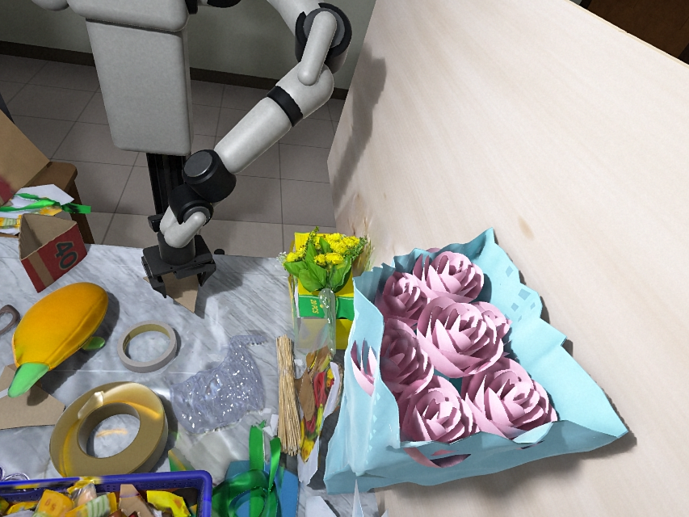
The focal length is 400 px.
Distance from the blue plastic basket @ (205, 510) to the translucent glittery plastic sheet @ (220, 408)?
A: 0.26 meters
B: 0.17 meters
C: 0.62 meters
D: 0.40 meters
B
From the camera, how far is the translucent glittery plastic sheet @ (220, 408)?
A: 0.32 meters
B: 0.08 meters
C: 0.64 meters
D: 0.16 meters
C
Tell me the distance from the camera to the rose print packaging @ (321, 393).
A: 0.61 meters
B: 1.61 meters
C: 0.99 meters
A
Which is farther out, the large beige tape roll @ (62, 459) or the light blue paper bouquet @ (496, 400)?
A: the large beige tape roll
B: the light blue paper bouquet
A
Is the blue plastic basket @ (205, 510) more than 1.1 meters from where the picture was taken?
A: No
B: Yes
A
